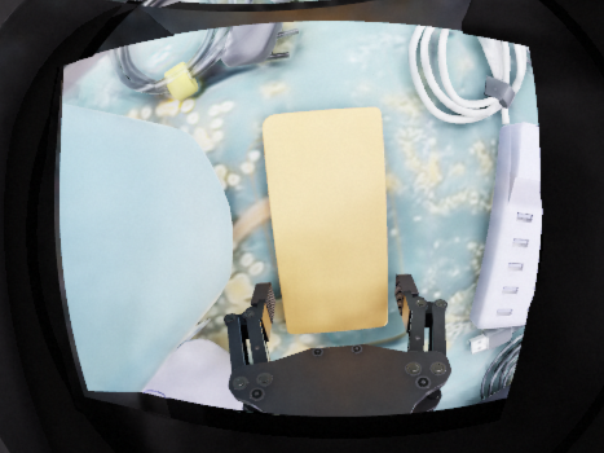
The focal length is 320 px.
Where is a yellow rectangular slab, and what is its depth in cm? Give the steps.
Location: (304, 183)
Endpoints: (321, 110), (336, 331)
Size in pixels = √((336 - 321)² + (331 - 110)²) = 222 px
Physical size ≈ 13.5 cm
Depth = focal length × physical size / size in pixels = 320 × 13.5 / 222 = 19.5 cm
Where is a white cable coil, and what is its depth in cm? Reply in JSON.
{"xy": [499, 58], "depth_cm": 16.4}
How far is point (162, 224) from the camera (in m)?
0.097
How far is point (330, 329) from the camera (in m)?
0.189
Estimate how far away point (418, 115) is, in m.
0.186
